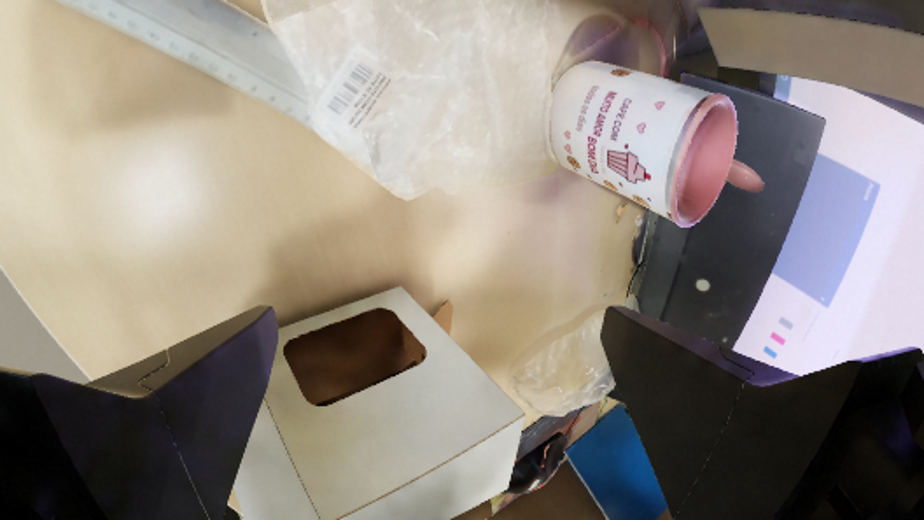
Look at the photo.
> Whether the ruler is to the gripper's right. Return JSON.
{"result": false}
> what's the forward distance to the surface at [660, 305] from the fingertips along the gripper's pointing direction
Use inches. Roughly is fine. Return JSON.
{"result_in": 11}
> Quick sanity check: is the bubble wrap sheet located at [384, 65] closer than 7.7 in to the end effector tips? Return JSON.
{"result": true}
> In this image, is the surface at [851, 189] less than 30 in from the tips of the fingers? Return JSON.
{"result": true}
> distance left right from fingers to the surface at [660, 305]? Use inches. Roughly is fine. Return JSON. Positive means left.
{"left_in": -11}
> From the hand camera, give the ruler's vertical offset from the gripper centerline. Use inches. Roughly is fine. Return JSON. Use signs: + is down.
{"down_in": -4}
